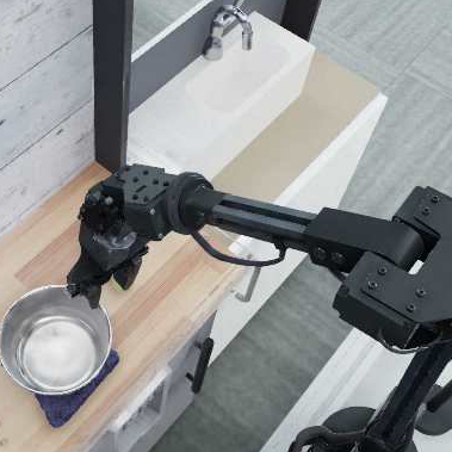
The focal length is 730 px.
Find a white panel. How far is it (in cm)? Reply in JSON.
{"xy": [324, 172], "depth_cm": 111.2}
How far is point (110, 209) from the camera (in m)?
0.621
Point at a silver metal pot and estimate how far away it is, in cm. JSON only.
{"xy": [63, 360], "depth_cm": 78.0}
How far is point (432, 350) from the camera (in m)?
0.482
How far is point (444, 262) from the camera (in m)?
0.426
